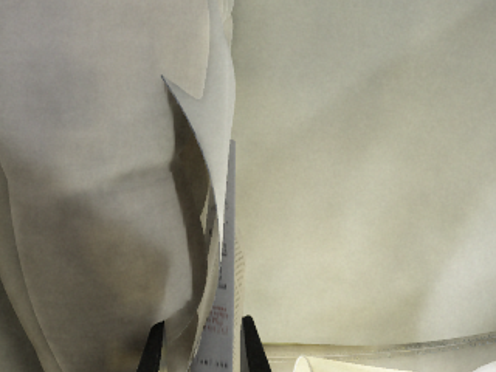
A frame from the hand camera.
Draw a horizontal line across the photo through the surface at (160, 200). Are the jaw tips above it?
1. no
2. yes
1
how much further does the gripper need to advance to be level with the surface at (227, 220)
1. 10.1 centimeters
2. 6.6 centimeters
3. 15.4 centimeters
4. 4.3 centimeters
1
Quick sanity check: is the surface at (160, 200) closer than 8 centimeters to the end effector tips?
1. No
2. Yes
2
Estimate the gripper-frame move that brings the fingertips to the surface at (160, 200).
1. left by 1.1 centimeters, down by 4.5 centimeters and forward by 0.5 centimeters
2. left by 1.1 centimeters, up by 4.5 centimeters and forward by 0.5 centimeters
2
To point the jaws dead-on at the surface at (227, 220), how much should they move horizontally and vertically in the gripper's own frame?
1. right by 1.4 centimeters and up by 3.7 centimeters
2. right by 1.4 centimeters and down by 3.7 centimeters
2
